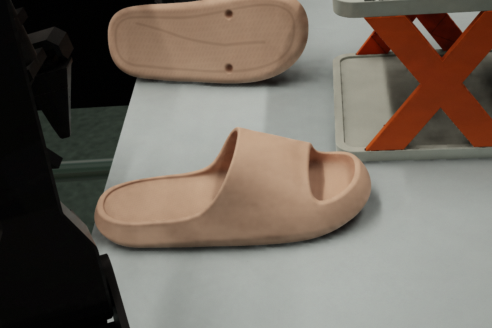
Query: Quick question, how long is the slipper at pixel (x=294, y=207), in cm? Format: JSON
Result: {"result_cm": 25.4}
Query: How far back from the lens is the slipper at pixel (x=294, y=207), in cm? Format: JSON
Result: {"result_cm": 74.3}
